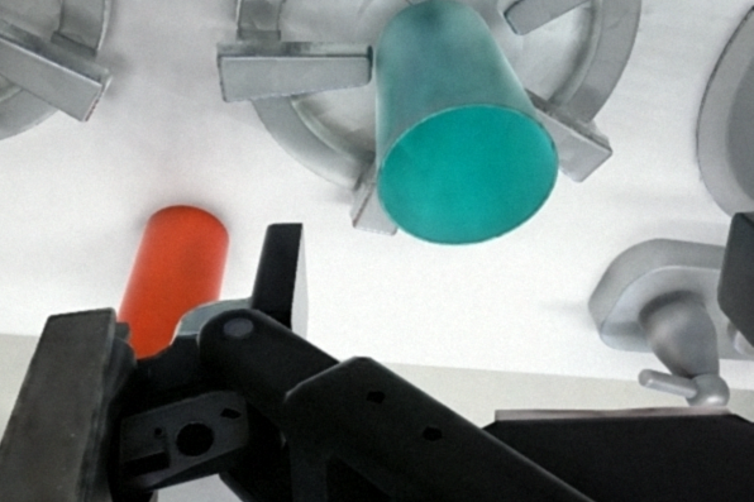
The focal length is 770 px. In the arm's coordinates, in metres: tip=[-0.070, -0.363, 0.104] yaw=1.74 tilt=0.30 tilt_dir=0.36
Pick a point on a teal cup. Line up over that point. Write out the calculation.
Teal cup: at (433, 142)
Spot straight below the gripper: (435, 20)
Error right in the picture ≈ -0.002 m
Error up in the picture ≈ -0.031 m
Picture right, in the arm's axes = (cos(yaw), sin(yaw)) = (cos(1.74), sin(1.74)) = (-0.168, 0.986)
Picture up, in the arm's axes = (-sin(yaw), cos(yaw)) = (-0.986, -0.168)
Move = error right × picture right + error up × picture up = -0.002 × (-0.168, 0.986) + (-0.031) × (-0.986, -0.168) = (0.031, 0.003) m
Goal = tip + move = (-0.070, -0.363) + (0.031, 0.003) = (-0.039, -0.360) m
Length of the move = √(0.031² + 0.003²) = 0.031 m
Lined up before the move (within 0.02 m)? 0.031 ≥ 0.02, so no
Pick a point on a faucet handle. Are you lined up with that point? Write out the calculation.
Faucet handle: at (696, 364)
Spot straight below the gripper: (435, 20)
Error right in the picture ≈ 0.109 m
Error up in the picture ≈ -0.139 m
Picture right, in the arm's axes = (cos(yaw), sin(yaw)) = (cos(1.74), sin(1.74)) = (-0.168, 0.986)
Picture up, in the arm's axes = (-sin(yaw), cos(yaw)) = (-0.986, -0.168)
Move = error right × picture right + error up × picture up = 0.109 × (-0.168, 0.986) + (-0.139) × (-0.986, -0.168) = (0.119, 0.131) m
Goal = tip + move = (-0.070, -0.363) + (0.119, 0.131) = (0.049, -0.232) m
Length of the move = √(0.119² + 0.131²) = 0.177 m
Lined up (within 0.02 m)? 0.177 ≥ 0.02, so no
